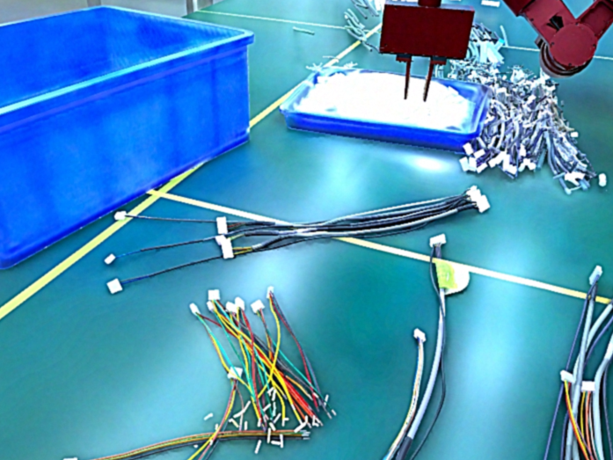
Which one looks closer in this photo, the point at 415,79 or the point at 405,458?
the point at 405,458

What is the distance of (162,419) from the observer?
47.0cm

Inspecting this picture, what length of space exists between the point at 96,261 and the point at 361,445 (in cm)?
37.3

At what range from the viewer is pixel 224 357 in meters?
0.535

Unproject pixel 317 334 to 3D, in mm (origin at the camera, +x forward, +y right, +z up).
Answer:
(568, 11, -103)

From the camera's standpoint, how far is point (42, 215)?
0.657m

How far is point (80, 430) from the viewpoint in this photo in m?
0.458

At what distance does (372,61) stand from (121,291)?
1000 millimetres

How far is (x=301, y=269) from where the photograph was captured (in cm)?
66.2

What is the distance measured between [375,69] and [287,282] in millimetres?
862

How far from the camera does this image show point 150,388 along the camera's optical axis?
499 mm

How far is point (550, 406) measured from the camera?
0.501m

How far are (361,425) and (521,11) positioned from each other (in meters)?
0.696

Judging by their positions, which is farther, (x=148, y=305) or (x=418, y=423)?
(x=148, y=305)

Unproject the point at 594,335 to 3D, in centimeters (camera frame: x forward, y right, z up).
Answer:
(58.5, 29.1, -10.7)

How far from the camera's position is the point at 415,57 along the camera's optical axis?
4.798 ft
